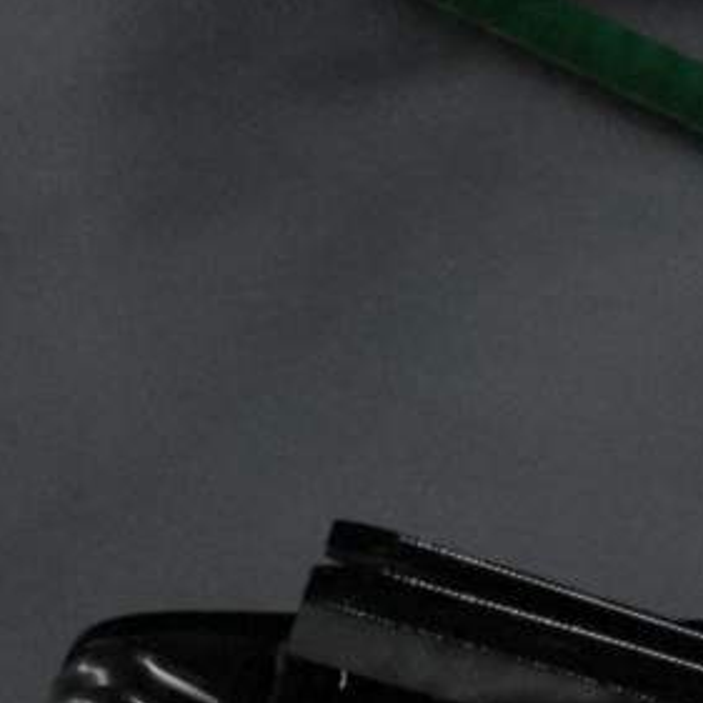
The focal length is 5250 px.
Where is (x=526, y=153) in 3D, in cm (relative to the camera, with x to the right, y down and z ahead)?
(2.3, -2.6, 68.1)

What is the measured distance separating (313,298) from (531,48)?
0.271ft

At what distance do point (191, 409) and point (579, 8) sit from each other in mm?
116

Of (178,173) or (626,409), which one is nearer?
(626,409)

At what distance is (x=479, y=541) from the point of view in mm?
580

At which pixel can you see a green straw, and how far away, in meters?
[499,1], 0.714 meters

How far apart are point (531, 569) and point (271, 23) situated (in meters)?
0.173

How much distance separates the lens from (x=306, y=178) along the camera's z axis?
67.7 cm

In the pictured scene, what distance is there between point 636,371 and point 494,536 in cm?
4.6

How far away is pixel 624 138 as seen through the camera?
684mm

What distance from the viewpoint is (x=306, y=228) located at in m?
0.662

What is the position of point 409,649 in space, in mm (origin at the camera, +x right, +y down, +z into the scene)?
(5, 27, 476)

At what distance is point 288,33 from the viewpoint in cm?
72.4

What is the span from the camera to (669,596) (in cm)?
56.6

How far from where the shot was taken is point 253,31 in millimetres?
726

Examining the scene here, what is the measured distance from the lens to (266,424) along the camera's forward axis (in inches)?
24.02
